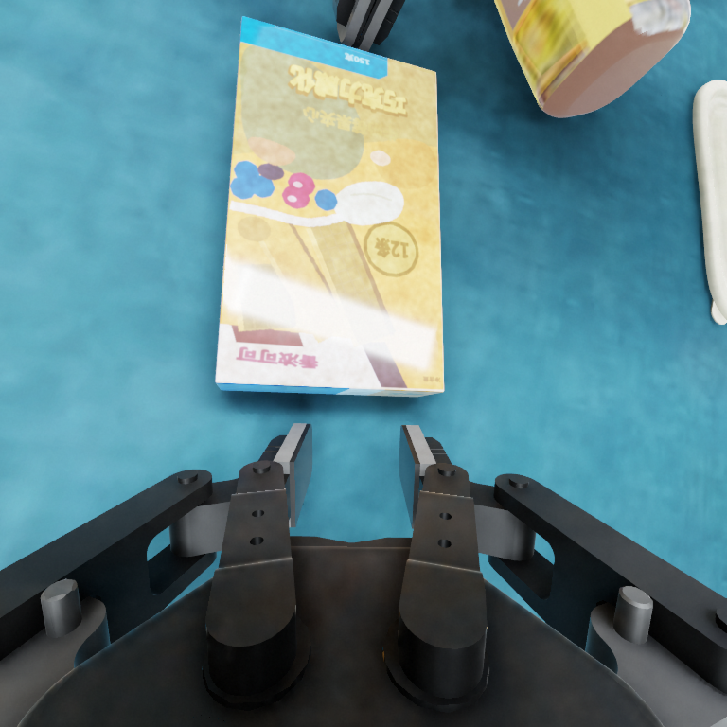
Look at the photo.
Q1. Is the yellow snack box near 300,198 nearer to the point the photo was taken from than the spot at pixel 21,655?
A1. No.

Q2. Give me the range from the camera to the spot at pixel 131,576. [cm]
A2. 8.2 cm.

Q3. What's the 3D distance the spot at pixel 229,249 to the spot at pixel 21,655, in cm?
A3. 11.9 cm.

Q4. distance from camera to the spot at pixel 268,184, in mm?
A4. 150 mm.

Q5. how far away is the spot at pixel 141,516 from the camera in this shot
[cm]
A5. 8.7 cm.

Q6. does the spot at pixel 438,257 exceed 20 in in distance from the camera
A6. No.

